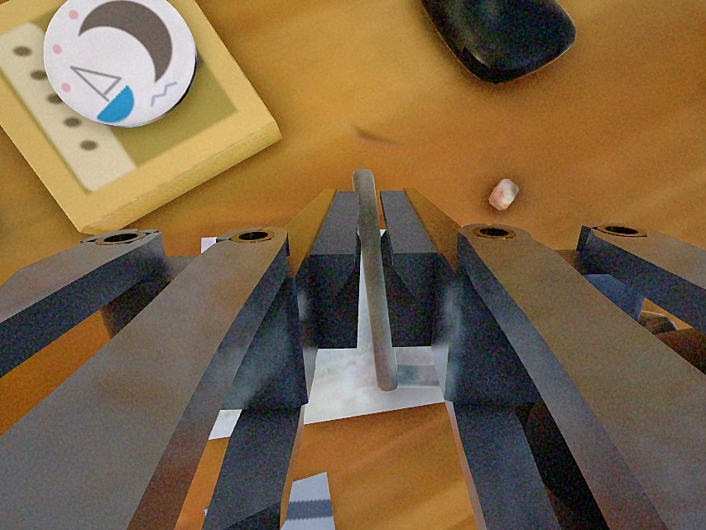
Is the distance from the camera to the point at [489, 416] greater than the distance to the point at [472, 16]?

no

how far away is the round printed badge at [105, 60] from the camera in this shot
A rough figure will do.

14 centimetres

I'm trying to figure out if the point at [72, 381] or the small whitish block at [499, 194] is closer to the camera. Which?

the point at [72, 381]

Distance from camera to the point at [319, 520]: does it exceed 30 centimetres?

no

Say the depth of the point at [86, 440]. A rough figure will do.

2 centimetres

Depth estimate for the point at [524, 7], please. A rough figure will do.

15 centimetres

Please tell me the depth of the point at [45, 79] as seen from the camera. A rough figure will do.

15 centimetres

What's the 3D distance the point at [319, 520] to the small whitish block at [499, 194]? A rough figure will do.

18 centimetres

